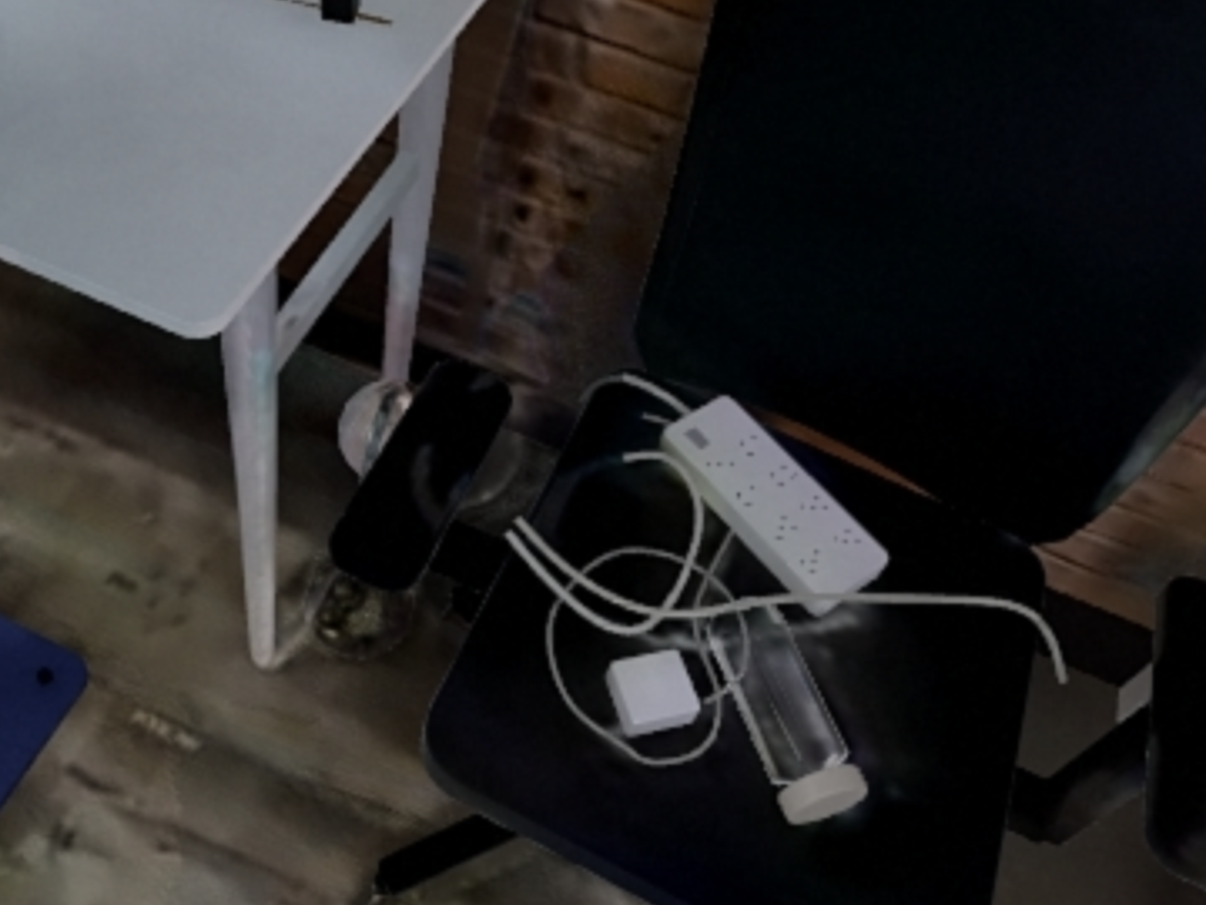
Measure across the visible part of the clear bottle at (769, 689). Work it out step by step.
Real size ≈ 6.4 cm
Edge pixels: (737, 705), (809, 671)
Apparent size = sqrt((809 - 737)^2 + (705 - 671)^2) = 80 px
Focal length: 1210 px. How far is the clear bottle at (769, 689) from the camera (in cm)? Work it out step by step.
Depth = focal length * real size / apparent size = 1210 * 6.4 / 80 = 96.8 cm
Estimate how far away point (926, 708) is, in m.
1.02
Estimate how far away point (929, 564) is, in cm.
111.5
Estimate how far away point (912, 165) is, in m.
1.01
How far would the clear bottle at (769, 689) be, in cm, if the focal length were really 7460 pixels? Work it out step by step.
Depth = focal length * real size / apparent size = 7460 * 6.4 / 80 = 596.8 cm
